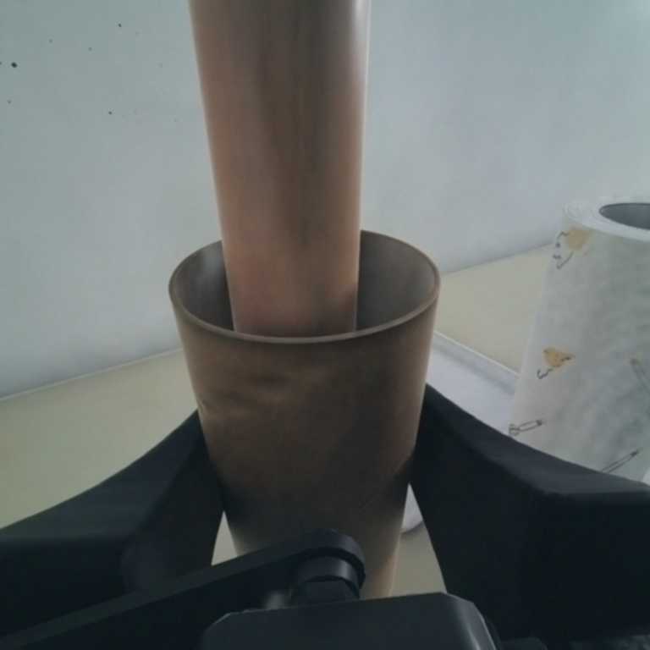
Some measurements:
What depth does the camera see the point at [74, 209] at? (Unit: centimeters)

40.4 centimeters.

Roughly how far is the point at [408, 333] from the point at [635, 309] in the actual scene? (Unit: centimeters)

17.0 centimeters.

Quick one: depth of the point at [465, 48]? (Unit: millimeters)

534 millimeters.

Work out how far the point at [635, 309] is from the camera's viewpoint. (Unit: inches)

6.9 inches.

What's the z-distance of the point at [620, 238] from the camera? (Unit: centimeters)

16.9 centimeters.

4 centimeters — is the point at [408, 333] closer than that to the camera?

No.

